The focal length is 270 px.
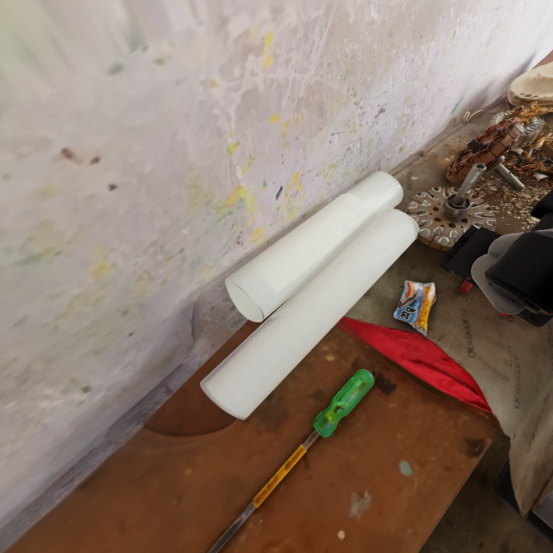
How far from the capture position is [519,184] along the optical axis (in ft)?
1.623

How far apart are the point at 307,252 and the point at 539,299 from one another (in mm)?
256

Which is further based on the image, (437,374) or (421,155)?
(421,155)

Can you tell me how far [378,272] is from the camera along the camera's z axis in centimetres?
41.2

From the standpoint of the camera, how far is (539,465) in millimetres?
352

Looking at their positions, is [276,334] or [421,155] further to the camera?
[421,155]

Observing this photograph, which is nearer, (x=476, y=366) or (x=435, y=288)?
(x=476, y=366)

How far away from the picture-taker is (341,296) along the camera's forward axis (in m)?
0.382

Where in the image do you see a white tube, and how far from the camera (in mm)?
(321, 311), 371 mm

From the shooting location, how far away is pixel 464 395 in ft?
1.151

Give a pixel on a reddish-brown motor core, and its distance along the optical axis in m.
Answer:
[492, 154], 0.444 m

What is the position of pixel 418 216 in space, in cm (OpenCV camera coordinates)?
(24.6, -10.4, 45.8)

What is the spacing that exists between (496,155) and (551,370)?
1.111 ft

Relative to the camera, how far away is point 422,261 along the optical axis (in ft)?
1.523

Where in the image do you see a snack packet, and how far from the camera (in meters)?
(415, 299), 0.413 meters

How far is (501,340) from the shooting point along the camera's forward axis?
372 mm

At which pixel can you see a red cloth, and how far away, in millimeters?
(393, 344), 401 millimeters

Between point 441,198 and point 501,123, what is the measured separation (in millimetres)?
180

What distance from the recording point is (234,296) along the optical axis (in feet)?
1.404

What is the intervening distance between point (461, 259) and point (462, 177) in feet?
0.790

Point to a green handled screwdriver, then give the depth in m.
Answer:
(345,397), 0.354 m

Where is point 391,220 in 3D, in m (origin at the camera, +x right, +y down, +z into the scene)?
(0.185, -0.091, 0.426)
